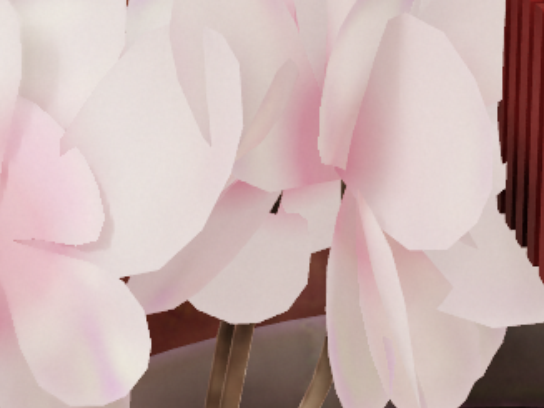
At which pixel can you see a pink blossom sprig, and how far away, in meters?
(190,180), 0.103 meters

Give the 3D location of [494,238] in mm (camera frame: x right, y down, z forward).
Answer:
(20, 3, 125)

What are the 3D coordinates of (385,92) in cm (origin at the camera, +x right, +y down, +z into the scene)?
(0.9, -0.9, 11.3)

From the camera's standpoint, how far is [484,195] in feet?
0.34

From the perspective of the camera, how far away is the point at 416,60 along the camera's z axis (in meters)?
0.11

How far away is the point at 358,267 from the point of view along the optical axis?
0.12m

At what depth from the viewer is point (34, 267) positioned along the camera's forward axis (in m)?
0.11

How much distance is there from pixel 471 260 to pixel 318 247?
0.01 metres

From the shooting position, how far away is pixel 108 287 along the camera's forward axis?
105 mm

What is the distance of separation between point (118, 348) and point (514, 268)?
4.0cm

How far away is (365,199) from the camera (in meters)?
0.12

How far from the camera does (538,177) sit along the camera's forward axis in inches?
4.33

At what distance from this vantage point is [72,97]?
4.24 inches
